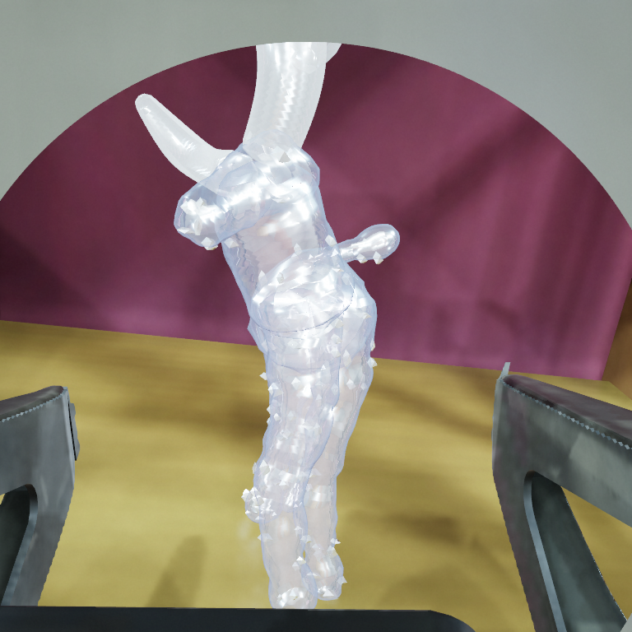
Q: Depth of point x=363, y=421 minus depth of point x=60, y=569?
A: 0.101 m, approximately.
Q: point x=428, y=127 or point x=607, y=547 nearer to camera
A: Point x=607, y=547 is the nearer one.
Q: distance point x=428, y=127 and point x=363, y=421
A: About 0.152 m, straight-line.
Q: So how far away from us is point x=332, y=117 in this picture?
A: I'd estimate 0.339 m.
Q: What depth would a depth sensor at the camera report for point x=321, y=178?
A: About 0.349 m.
